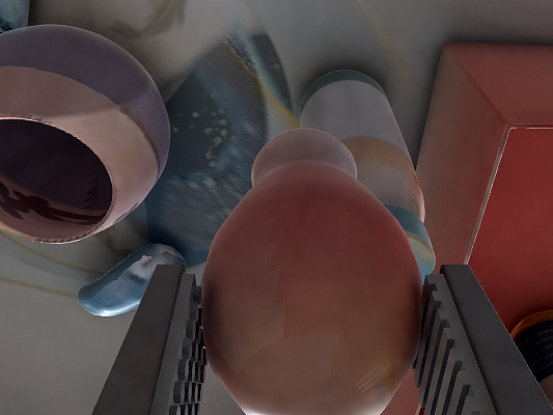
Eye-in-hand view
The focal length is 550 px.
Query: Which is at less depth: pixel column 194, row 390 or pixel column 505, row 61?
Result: Pixel column 194, row 390.
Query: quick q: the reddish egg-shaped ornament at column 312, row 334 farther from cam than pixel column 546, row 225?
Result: No.
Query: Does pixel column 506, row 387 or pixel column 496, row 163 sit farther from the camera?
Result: Pixel column 496, row 163.
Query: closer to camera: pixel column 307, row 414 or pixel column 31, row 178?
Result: Pixel column 307, row 414.
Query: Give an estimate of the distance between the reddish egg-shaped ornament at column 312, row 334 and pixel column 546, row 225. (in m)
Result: 0.348m.
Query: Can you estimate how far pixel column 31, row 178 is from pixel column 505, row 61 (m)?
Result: 0.276m.
